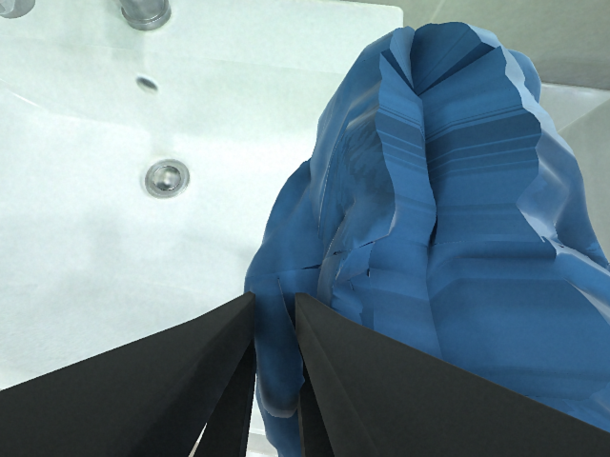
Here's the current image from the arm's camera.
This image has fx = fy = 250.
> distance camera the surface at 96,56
25.4 centimetres, roughly.
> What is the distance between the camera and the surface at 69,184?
The surface at 69,184 sits about 31.0 centimetres away.
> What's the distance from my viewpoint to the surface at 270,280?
The depth is 7.1 centimetres.
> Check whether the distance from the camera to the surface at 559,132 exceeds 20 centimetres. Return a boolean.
true
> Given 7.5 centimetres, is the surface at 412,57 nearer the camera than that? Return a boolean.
false
